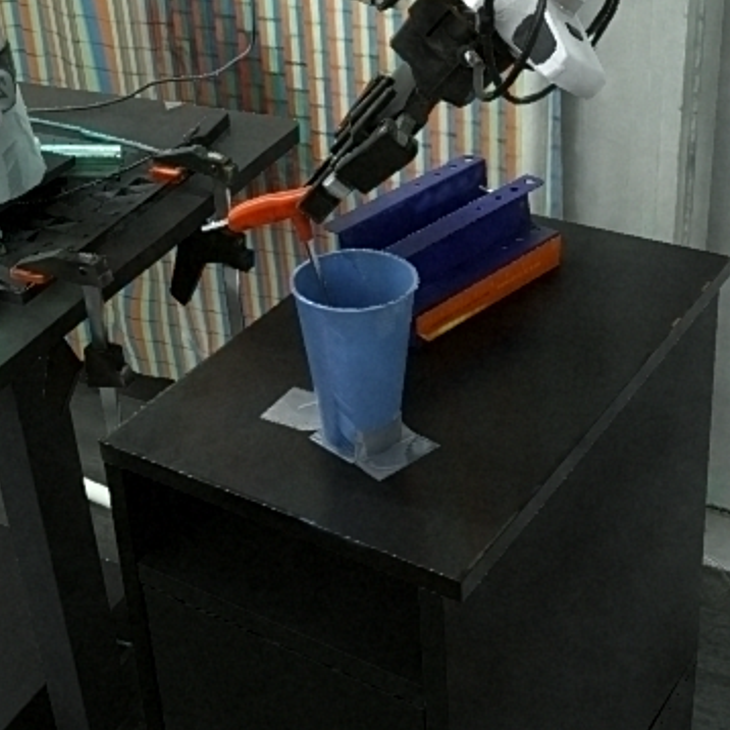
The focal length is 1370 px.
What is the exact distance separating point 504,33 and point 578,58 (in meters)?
0.048

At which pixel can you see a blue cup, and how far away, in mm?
(370,394), 994 mm

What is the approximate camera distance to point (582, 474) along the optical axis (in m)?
1.096

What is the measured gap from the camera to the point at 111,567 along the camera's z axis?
6.453 feet

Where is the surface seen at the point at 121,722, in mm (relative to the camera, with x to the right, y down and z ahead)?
(-324, 474, 1845)

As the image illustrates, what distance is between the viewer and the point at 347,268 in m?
1.021

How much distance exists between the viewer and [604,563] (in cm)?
119.2

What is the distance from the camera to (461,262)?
3.954 feet

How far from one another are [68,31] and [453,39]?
1.662 metres

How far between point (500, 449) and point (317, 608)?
0.185 meters

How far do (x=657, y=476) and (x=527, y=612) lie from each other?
0.831 ft

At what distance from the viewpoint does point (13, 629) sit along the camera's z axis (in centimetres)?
187.3

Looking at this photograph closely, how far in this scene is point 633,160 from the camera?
2054mm

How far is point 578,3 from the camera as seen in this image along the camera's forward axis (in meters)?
0.870

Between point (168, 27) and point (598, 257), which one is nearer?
point (598, 257)

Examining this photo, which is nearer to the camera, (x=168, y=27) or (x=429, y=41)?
(x=429, y=41)

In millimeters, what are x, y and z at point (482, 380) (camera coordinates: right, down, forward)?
(93, 11, 1109)
